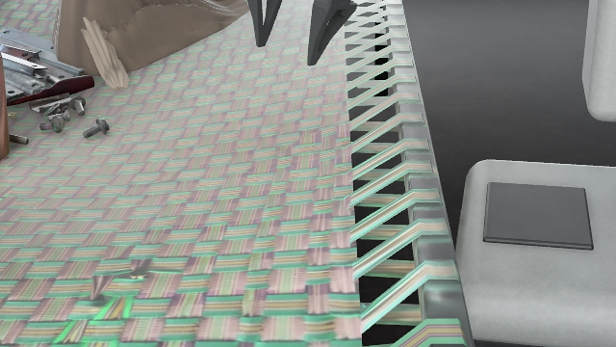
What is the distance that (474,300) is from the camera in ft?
3.965

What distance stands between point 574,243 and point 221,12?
80.6 centimetres

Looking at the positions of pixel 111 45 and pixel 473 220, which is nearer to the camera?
pixel 473 220

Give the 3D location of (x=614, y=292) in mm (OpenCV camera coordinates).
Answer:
(386, 150, 1188)

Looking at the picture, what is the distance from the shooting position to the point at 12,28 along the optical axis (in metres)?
1.703

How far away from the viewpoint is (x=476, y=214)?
1405 mm

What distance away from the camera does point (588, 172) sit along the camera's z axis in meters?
1.534

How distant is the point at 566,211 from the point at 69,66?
0.833 metres

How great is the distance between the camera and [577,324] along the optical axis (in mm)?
1183

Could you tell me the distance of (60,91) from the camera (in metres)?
1.477

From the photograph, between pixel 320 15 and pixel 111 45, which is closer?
pixel 320 15

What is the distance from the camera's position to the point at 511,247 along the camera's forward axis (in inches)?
51.23

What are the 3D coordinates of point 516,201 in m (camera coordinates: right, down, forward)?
(0.314, 0.043, 1.419)

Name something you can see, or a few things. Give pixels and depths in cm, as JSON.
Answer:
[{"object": "dark red screwdriver", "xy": [76, 84], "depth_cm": 149.2}, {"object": "bracket", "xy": [40, 44], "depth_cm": 164.8}, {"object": "dark grey metal hardware", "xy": [104, 128], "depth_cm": 131.5}]

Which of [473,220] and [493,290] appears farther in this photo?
[473,220]

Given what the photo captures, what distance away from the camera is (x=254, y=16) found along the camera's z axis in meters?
1.012

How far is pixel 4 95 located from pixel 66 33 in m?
0.344

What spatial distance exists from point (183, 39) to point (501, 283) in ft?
2.428
